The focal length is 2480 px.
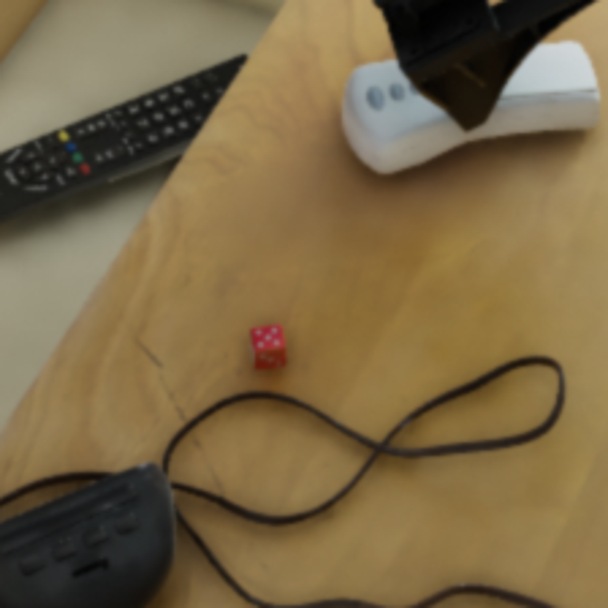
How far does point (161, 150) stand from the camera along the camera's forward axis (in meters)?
1.545

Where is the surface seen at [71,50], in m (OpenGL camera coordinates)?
(-0.154, 0.168, -1.636)

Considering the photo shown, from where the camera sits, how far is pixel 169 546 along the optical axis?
111.2 centimetres

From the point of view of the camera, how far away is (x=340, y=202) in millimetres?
1272

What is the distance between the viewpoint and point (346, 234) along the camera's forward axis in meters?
1.259

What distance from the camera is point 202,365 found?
3.971ft

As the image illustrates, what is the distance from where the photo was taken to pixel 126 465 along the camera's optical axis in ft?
3.856

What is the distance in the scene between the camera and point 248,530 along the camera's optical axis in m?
1.151

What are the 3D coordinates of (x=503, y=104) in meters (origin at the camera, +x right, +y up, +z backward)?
(0.102, 0.102, -1.267)

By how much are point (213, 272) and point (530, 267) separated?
15.9 centimetres

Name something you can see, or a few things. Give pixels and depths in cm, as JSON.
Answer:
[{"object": "black power cord", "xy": [327, 606], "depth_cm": 110.3}, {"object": "black remote control", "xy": [177, 115], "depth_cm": 156.0}]

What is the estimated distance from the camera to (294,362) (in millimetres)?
1210

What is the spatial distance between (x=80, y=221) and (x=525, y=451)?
0.460 m

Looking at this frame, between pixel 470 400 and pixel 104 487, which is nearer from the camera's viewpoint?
pixel 104 487

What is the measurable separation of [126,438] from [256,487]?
69 millimetres

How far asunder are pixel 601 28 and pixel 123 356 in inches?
13.02
